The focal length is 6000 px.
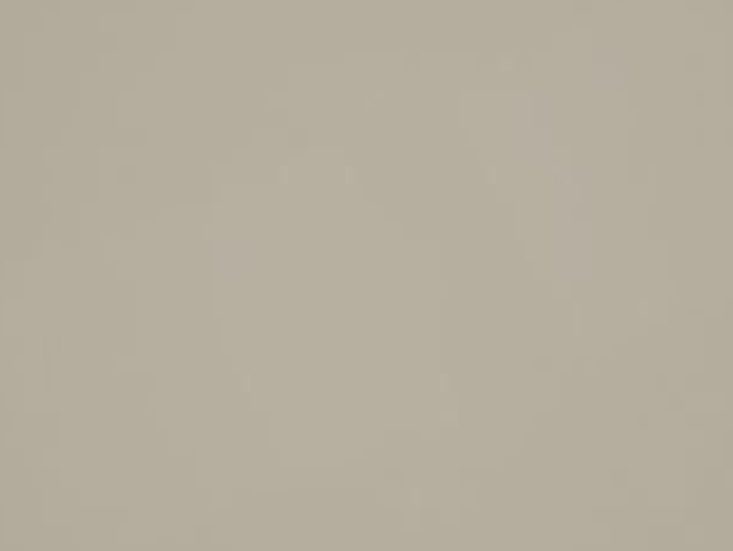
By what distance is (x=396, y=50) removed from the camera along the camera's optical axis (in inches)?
40.34

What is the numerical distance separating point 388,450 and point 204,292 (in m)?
0.043

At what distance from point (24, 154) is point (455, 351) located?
0.270 feet

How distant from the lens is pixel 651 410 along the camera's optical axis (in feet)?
3.421

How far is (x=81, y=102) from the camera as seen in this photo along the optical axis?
1021 millimetres

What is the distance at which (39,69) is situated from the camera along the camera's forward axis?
40.10 inches

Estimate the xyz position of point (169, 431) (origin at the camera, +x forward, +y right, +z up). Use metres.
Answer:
(1.034, -0.034, -0.027)

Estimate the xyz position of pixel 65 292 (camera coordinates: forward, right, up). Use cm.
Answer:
(102.7, -5.2, -0.3)

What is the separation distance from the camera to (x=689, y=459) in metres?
1.045

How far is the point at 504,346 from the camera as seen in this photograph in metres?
1.037

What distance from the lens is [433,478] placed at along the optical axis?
3.415 ft

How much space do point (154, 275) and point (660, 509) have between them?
0.098 metres

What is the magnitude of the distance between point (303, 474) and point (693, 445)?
6.8 cm

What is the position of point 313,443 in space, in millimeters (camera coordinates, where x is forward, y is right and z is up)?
(1037, -9, -29)

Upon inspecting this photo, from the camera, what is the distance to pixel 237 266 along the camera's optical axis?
3.377 ft

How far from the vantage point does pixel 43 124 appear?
3.348 ft

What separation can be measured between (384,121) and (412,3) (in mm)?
21

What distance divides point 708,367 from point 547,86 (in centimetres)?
5.8
